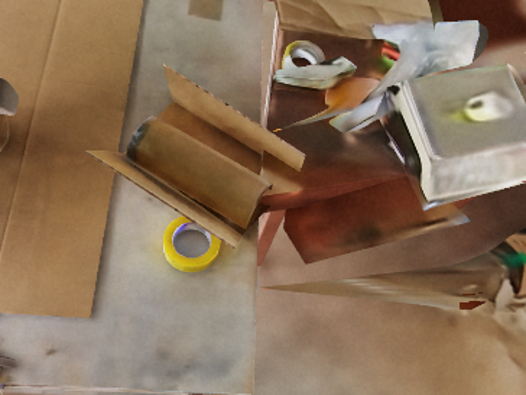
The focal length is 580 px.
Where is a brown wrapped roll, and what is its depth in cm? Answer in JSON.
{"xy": [220, 172], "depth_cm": 128.6}
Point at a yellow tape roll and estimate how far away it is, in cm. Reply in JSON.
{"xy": [174, 229], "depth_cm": 129.8}
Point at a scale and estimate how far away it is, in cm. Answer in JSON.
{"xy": [499, 129], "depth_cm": 143.8}
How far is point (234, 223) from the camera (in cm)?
137.7
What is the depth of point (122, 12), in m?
1.542
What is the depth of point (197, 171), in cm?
128.2
